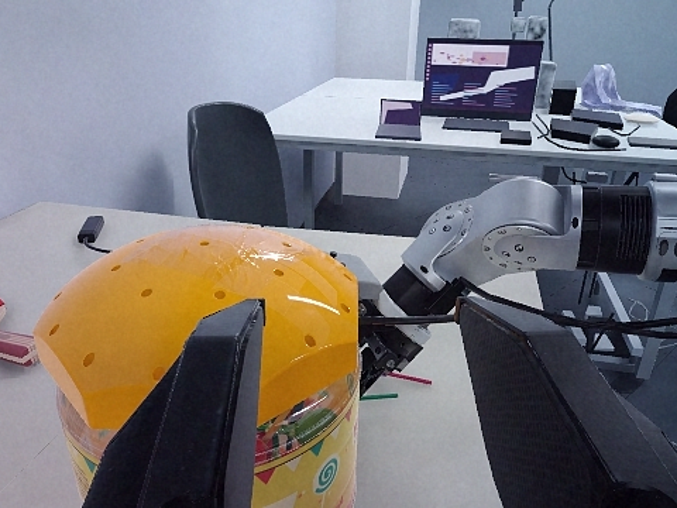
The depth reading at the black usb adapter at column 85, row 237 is 785 mm.
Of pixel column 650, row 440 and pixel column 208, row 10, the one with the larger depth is pixel column 208, row 10.
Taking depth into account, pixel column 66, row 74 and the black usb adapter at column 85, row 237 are 414 mm apart.
